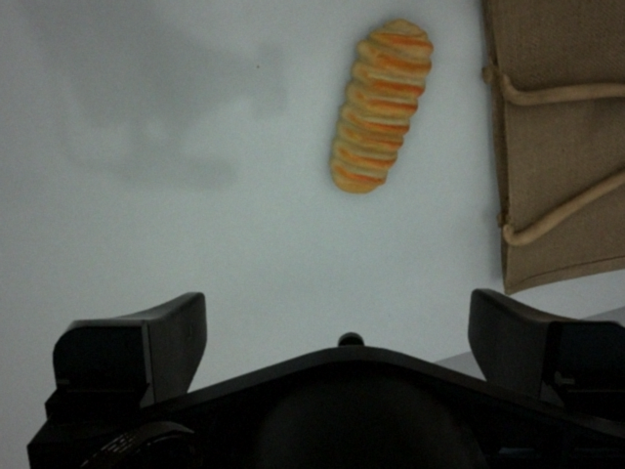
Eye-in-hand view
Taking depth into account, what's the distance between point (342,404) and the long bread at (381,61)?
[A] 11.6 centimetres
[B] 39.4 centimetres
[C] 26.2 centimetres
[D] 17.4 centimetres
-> B
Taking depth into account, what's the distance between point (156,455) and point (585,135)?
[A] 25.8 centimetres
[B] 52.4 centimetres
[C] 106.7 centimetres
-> B
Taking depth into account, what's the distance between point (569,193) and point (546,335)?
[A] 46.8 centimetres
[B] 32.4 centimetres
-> A
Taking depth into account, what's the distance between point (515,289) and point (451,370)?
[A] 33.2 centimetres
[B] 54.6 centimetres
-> B
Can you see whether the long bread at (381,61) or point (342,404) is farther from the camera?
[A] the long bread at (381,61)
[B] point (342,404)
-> A
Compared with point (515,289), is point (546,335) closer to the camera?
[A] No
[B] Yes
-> B
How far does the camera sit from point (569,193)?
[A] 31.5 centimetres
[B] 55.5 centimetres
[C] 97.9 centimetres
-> B
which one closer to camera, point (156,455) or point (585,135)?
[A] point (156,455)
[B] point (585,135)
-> A
